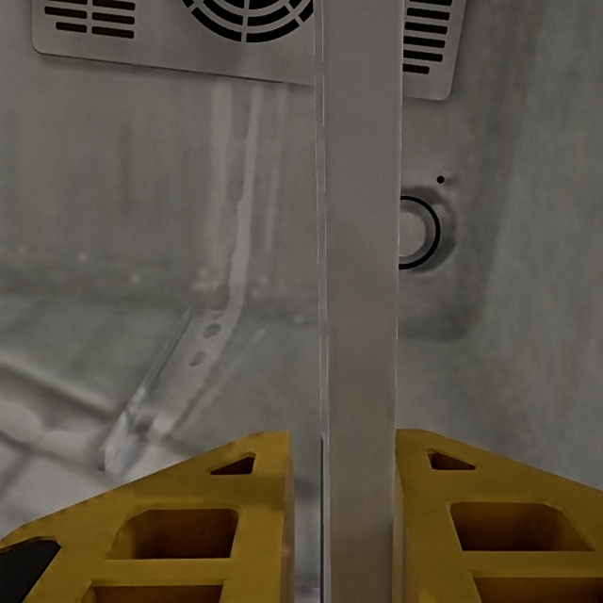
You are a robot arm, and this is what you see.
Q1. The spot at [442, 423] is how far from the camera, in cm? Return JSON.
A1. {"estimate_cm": 28.8}

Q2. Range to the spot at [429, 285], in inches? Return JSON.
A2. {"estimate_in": 15.2}

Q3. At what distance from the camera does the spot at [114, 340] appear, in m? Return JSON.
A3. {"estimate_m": 0.329}

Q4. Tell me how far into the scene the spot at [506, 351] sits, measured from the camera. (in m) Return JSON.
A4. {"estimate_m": 0.321}

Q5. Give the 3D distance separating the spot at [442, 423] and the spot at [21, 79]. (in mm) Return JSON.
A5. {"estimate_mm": 264}

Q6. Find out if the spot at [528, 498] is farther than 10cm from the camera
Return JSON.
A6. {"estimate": false}

